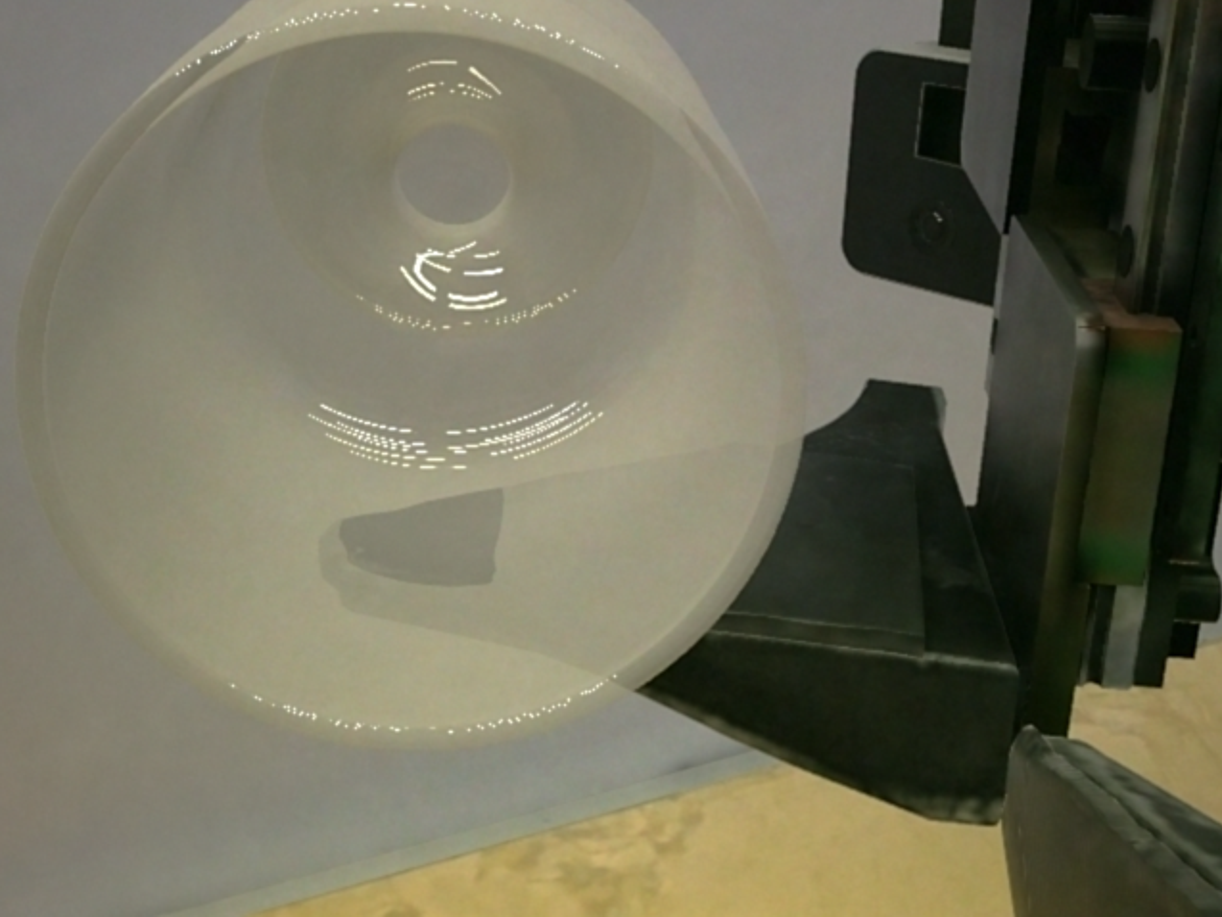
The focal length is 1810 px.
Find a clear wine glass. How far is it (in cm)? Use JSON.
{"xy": [415, 388], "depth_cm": 22.8}
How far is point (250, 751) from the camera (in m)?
0.684
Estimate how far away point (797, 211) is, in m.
0.692
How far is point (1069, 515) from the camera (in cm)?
19.3
